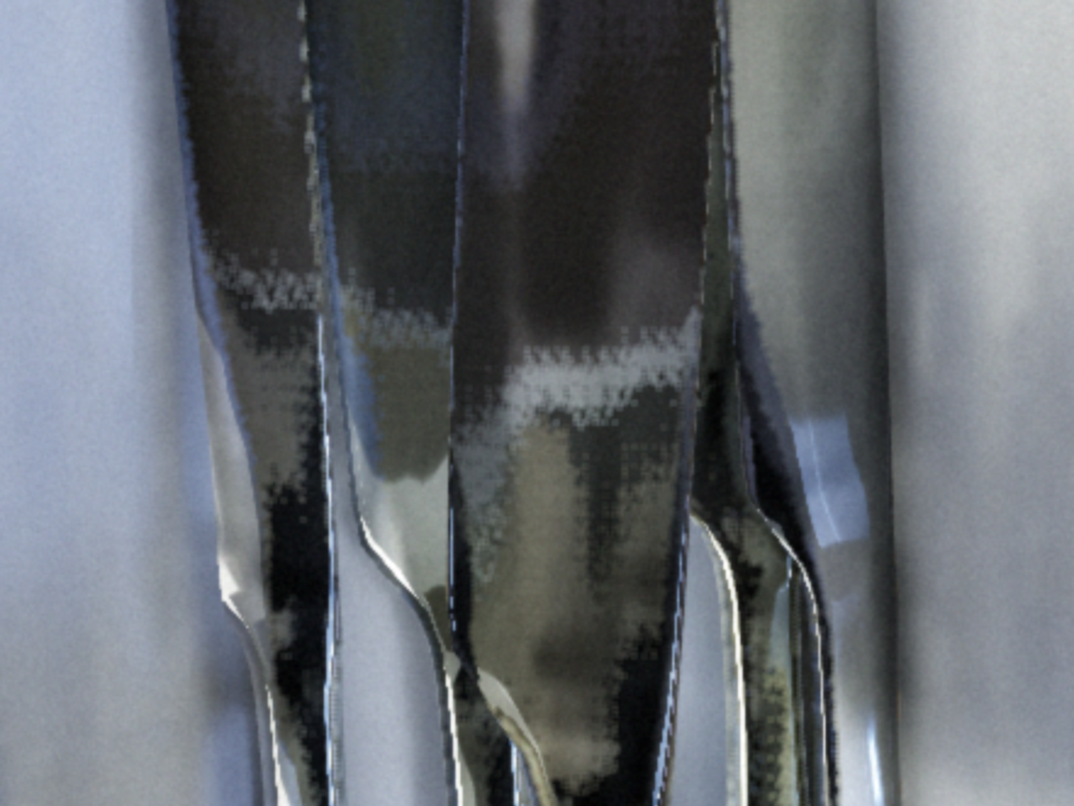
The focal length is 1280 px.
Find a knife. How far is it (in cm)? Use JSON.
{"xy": [578, 585], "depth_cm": 9.8}
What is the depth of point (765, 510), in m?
0.137
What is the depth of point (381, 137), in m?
0.136
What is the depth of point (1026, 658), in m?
0.117
